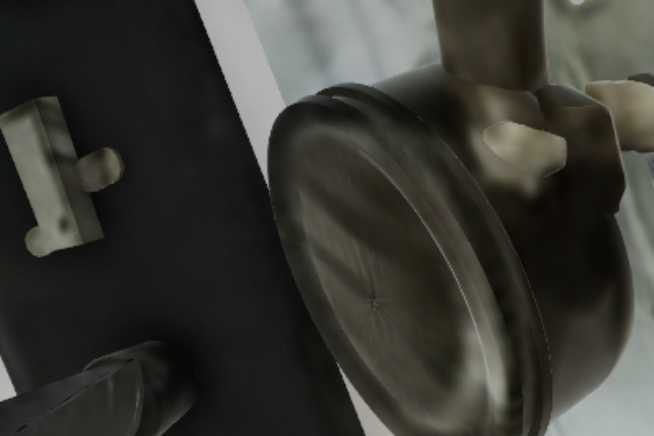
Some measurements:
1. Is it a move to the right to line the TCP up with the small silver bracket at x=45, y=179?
no
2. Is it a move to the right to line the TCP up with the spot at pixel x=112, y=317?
no
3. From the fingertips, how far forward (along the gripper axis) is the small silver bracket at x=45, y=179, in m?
0.105
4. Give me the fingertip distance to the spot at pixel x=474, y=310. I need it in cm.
2.7
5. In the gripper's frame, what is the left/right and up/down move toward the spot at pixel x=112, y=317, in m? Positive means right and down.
-0.084, 0.031
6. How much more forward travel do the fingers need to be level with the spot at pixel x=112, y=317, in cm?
10.8
